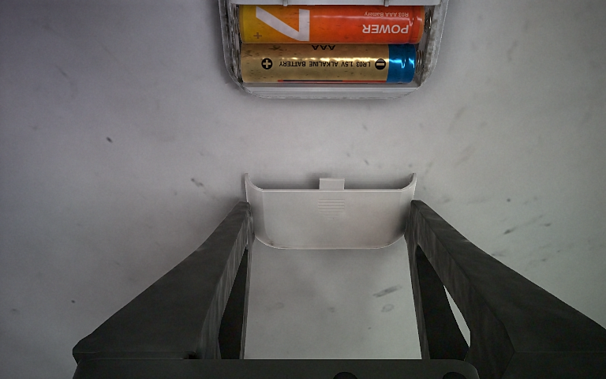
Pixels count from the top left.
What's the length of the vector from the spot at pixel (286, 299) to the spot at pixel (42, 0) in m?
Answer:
0.134 meters
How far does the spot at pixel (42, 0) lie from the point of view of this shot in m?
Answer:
0.125 meters
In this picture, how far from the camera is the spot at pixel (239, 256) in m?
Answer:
0.133 meters
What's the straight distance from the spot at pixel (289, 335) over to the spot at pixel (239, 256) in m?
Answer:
0.095 meters
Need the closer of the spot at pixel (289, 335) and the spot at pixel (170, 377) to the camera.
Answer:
the spot at pixel (170, 377)
